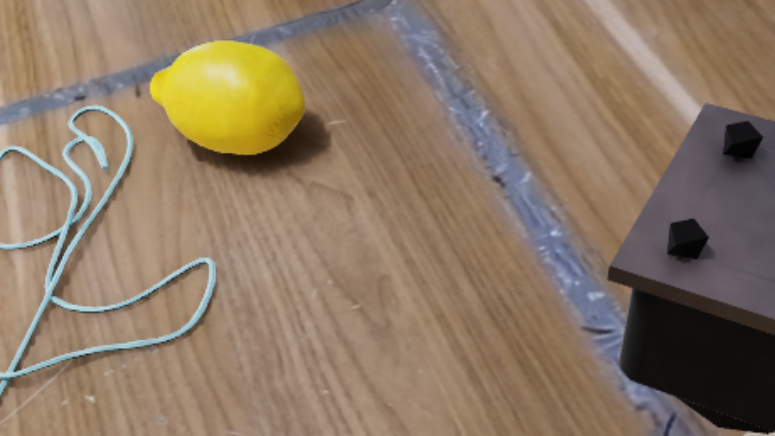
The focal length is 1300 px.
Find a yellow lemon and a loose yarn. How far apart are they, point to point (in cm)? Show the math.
Yellow lemon: at (238, 105), depth ≈ 64.9 cm
Loose yarn: at (91, 140), depth ≈ 72.3 cm
Difference across the image ≈ 8.2 cm
Depth difference = 72.3 - 64.9 = 7.4 cm
Distance = √(difference across the image² + depth difference²) = √(8.2² + 7.4²) = 11.0 cm
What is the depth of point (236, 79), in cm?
64.8
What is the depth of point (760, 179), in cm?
13.2
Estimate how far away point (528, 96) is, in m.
0.678
